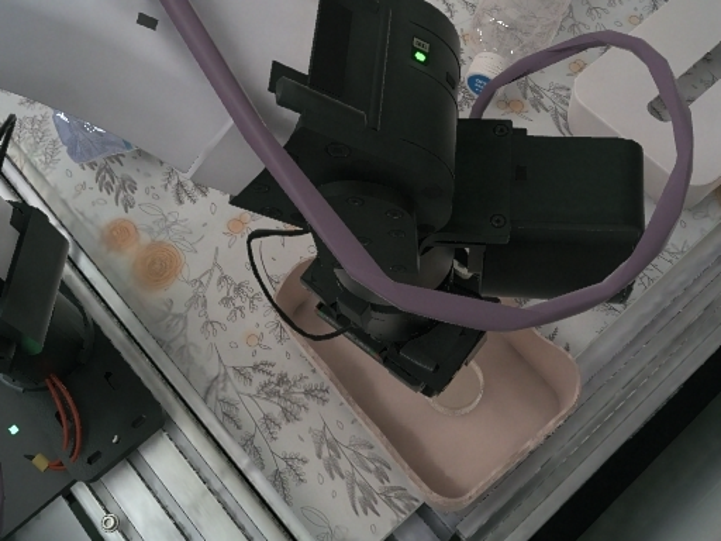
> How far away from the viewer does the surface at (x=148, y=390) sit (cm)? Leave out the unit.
52.6
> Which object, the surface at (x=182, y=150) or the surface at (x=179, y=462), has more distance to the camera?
surface at (x=179, y=462)
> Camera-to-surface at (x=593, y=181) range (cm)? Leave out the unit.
28.4
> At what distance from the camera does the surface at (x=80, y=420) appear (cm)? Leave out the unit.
52.1
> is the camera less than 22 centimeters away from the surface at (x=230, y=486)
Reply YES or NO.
NO
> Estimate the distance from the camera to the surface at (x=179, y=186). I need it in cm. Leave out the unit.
60.9
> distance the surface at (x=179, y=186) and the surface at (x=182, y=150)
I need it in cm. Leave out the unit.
38.6
